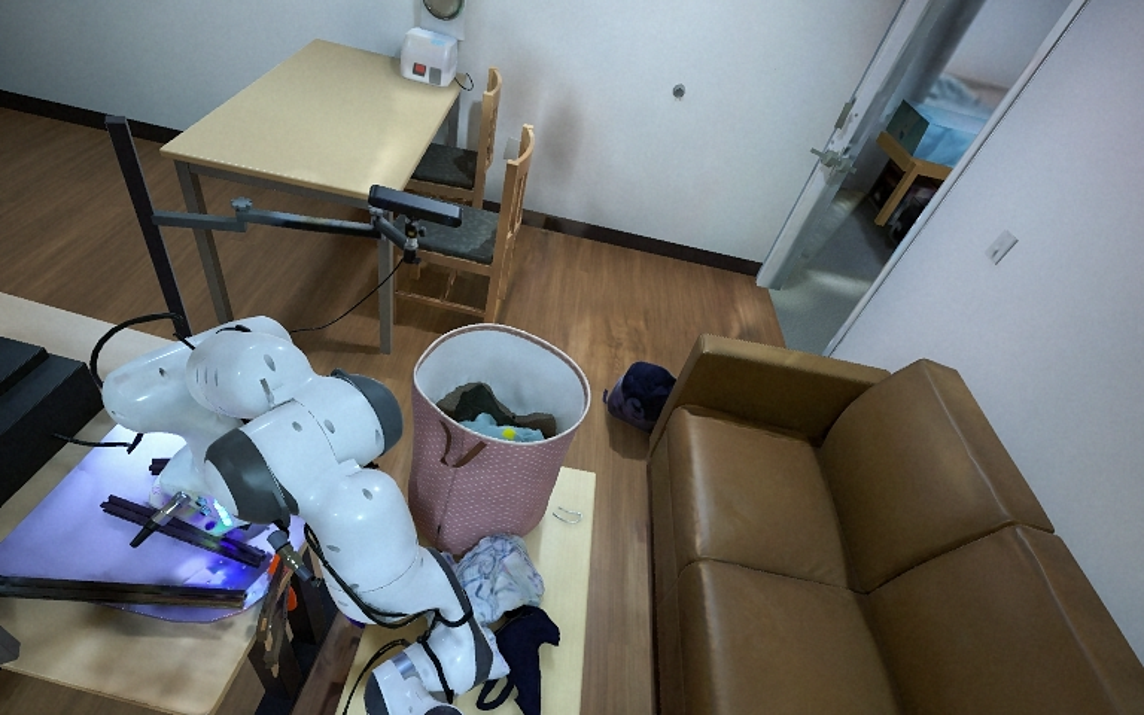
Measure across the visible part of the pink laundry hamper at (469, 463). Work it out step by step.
Physical size ≈ 56.5 cm
Edge pixels: (435, 546), (524, 332)
Apparent size = √((524 − 435)² + (546 − 332)²) = 232 px
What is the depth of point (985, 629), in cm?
130.5
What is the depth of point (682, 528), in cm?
168.1
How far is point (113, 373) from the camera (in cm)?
77.3
